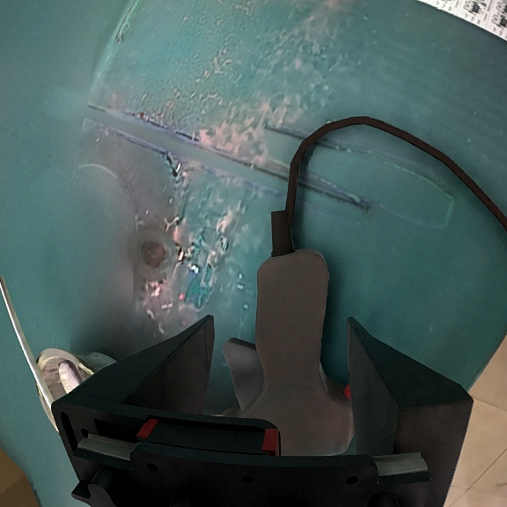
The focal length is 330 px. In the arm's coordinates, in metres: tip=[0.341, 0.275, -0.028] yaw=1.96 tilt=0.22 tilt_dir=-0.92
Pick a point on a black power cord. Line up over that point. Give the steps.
Black power cord: pixel (472, 187)
Spot straight below the gripper: (288, 331)
Gap right in the picture ≈ 0.093 m
Gap up in the picture ≈ 0.073 m
Picture right, in the arm's axes = (cos(yaw), sin(yaw)) = (cos(1.96), sin(1.96)) = (-0.379, 0.925)
Picture up, in the arm's axes = (-sin(yaw), cos(yaw)) = (-0.925, -0.379)
Move = gap right × picture right + gap up × picture up = 0.093 × (-0.379, 0.925) + 0.073 × (-0.925, -0.379) = (-0.103, 0.058) m
New position = tip + move = (0.341, 0.275) + (-0.103, 0.058) = (0.238, 0.333) m
Distance to move = √((-0.103)² + 0.058²) = 0.118 m
Lined up already (within 0.02 m)? 0.118 ≥ 0.02, so no
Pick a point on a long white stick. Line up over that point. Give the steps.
Long white stick: pixel (30, 360)
Spot straight below the gripper: (288, 331)
Gap right in the picture ≈ -0.223 m
Gap up in the picture ≈ -0.056 m
Picture right, in the arm's axes = (cos(yaw), sin(yaw)) = (cos(1.96), sin(1.96)) = (-0.379, 0.925)
Picture up, in the arm's axes = (-sin(yaw), cos(yaw)) = (-0.925, -0.379)
Move = gap right × picture right + gap up × picture up = -0.223 × (-0.379, 0.925) + (-0.056) × (-0.925, -0.379) = (0.136, -0.185) m
New position = tip + move = (0.341, 0.275) + (0.136, -0.185) = (0.477, 0.090) m
Distance to move = √(0.136² + (-0.185)²) = 0.230 m
Lined up already (within 0.02 m)? 0.230 ≥ 0.02, so no
